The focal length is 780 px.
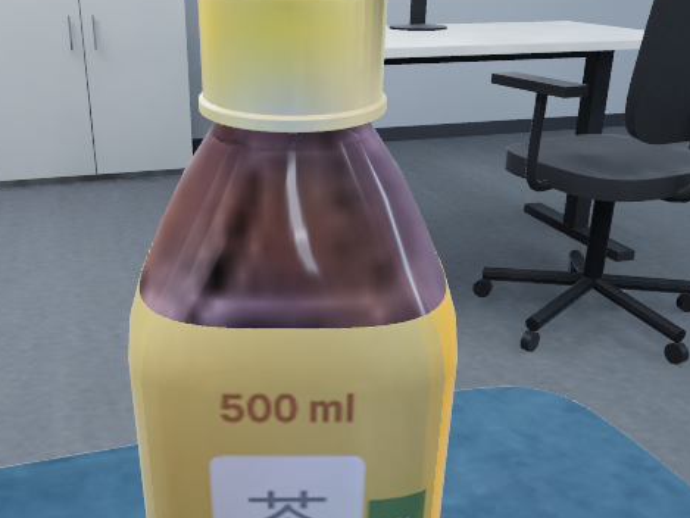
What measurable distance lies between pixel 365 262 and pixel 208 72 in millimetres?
40

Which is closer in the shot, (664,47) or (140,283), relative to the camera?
(140,283)

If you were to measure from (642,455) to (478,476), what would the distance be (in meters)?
0.08

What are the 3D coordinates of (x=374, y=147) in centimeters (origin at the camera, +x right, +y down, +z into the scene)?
(0.5, -1.9, 13.4)

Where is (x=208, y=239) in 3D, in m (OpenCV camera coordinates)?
(-0.022, -0.003, 0.125)

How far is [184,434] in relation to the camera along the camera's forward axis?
0.425 ft

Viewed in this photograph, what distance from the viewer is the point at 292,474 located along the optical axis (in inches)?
5.25

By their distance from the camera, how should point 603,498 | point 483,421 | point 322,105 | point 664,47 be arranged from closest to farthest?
point 322,105 < point 603,498 < point 483,421 < point 664,47

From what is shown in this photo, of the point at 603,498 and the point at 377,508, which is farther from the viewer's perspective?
the point at 603,498

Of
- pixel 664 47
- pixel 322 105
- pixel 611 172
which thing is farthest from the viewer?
pixel 611 172

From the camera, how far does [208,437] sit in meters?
0.13

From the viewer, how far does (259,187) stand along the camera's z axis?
124mm

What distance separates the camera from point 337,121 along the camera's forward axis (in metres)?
0.12

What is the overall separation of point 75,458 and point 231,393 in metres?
0.26

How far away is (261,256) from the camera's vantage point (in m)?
0.12

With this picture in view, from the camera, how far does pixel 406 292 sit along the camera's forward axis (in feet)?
0.42

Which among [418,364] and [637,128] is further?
[637,128]

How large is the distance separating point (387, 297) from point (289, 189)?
24mm

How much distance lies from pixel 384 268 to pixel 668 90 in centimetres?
186.5

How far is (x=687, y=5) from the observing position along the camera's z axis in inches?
67.18

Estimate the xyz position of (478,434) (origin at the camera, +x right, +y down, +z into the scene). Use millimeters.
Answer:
(66, 87, 384)

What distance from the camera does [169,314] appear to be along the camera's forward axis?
0.411ft

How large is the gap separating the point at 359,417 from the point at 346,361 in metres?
0.01
